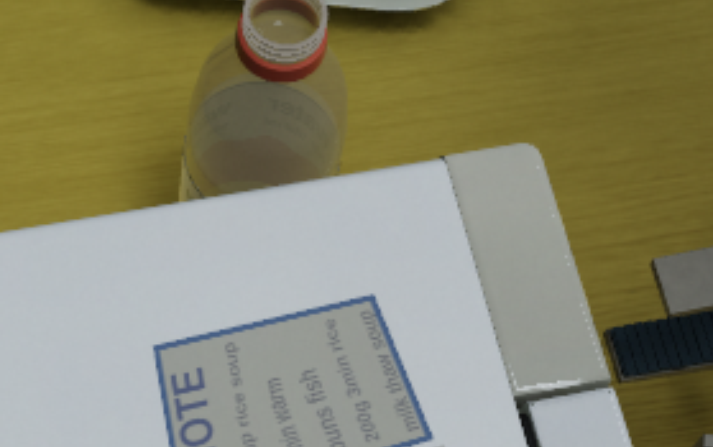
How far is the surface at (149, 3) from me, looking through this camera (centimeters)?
I'd say 86.5 centimetres.

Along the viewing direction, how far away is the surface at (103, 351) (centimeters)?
52.9 centimetres or so.

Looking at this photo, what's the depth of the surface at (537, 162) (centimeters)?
The surface at (537, 162) sits about 57.0 centimetres away.

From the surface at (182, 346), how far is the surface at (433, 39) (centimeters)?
They're about 37.2 centimetres apart.

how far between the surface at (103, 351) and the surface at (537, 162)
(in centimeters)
Around 14.1 centimetres.

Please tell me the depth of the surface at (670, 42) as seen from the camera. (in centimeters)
88.8 centimetres, roughly.

